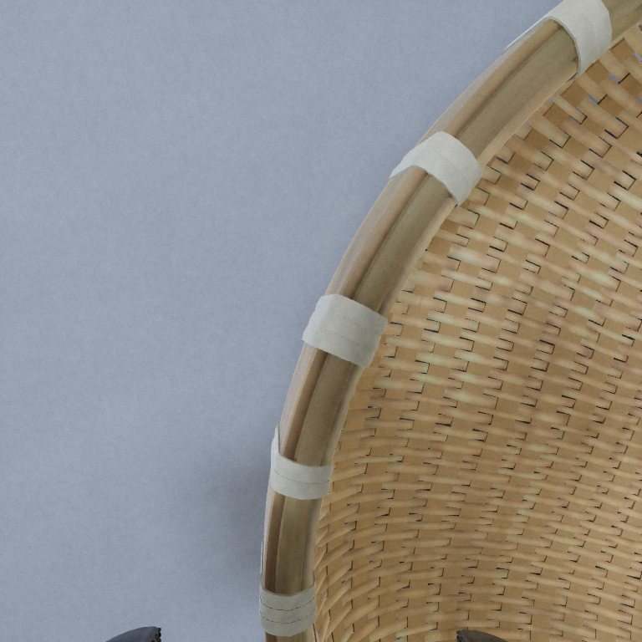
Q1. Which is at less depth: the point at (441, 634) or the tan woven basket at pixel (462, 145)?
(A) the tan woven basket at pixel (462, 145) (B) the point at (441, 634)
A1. (A)

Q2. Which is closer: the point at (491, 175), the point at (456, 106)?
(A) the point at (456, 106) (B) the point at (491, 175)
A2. (A)

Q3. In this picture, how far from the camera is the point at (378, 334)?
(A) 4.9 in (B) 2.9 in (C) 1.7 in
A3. (B)

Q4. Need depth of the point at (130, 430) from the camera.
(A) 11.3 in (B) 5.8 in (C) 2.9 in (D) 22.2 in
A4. (B)

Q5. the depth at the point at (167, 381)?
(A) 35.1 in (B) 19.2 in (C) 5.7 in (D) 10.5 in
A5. (C)

